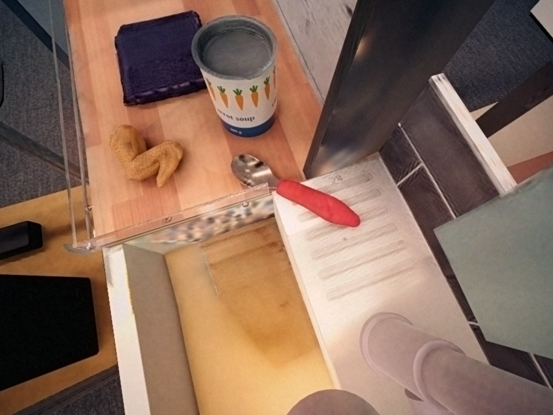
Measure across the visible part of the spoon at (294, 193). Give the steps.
Actual span ≈ 13.2 cm
Edge pixels: (231, 162), (358, 225)
Span in the image = √((358 − 231)² + (225 − 162)²) = 142 px
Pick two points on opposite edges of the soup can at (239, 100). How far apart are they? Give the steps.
Actual span ≈ 5.8 cm
Edge pixels: (213, 104), (276, 95)
Span in the image = √((276 − 213)² + (104 − 95)²) = 64 px
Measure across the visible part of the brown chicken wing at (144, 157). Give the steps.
Actual span ≈ 6.2 cm
Edge pixels: (109, 145), (175, 168)
Span in the image = √((175 − 109)² + (168 − 145)²) = 70 px
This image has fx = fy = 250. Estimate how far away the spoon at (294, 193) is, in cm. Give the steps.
Depth = focal length × actual span / span in the image = 250 × 13.2 / 142 = 23.2 cm
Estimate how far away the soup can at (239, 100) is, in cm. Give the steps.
Depth = focal length × actual span / span in the image = 250 × 5.8 / 64 = 22.7 cm
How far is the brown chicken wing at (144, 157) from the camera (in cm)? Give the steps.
Depth = focal length × actual span / span in the image = 250 × 6.2 / 70 = 22.1 cm
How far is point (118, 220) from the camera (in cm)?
22.5
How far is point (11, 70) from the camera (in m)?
0.899
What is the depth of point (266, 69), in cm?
18.4
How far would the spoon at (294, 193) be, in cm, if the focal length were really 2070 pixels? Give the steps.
Depth = focal length × actual span / span in the image = 2070 × 13.2 / 142 = 192.4 cm
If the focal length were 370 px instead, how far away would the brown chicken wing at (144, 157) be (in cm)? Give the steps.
Depth = focal length × actual span / span in the image = 370 × 6.2 / 70 = 32.8 cm
